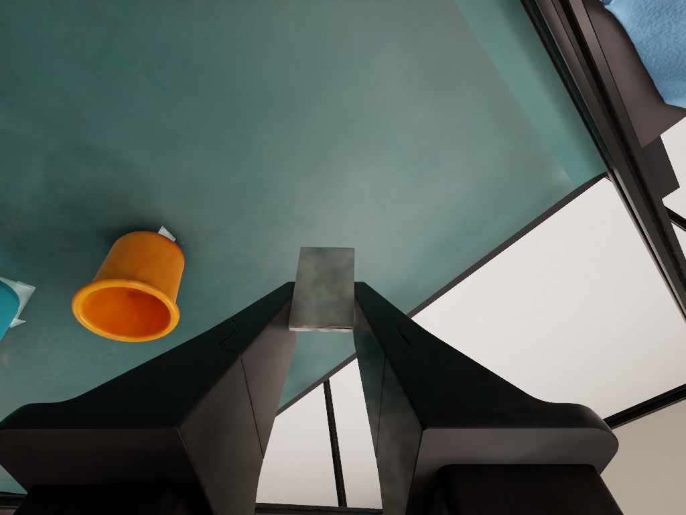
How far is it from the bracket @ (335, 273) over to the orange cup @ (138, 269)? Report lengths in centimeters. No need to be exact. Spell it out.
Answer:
seventeen centimetres
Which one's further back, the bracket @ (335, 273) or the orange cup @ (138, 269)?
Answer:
the orange cup
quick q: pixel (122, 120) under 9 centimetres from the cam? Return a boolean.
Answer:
false
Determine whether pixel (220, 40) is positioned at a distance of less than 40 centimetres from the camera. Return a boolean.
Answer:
true
